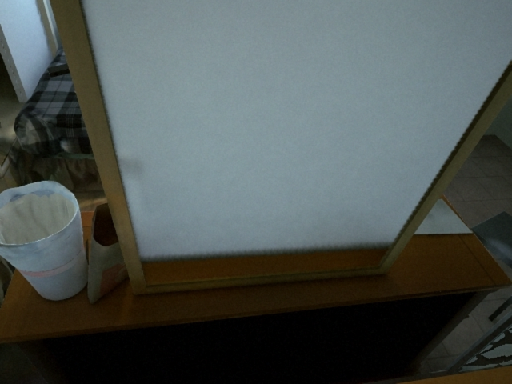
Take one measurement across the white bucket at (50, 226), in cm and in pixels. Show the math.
Physical size ≈ 36.9 cm
Opposite edges: (32, 183), (50, 299)
Size in pixels = √((50 - 32)² + (299 - 183)²) = 117 px
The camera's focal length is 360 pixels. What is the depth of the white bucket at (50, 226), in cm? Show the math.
Depth = focal length × physical size / size in pixels = 360 × 36.9 / 117 = 113.5 cm
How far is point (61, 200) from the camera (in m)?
1.080
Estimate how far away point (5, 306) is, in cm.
111.8
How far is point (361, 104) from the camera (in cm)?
76.8
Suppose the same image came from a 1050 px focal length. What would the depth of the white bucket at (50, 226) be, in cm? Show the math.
Depth = focal length × physical size / size in pixels = 1050 × 36.9 / 117 = 331.2 cm
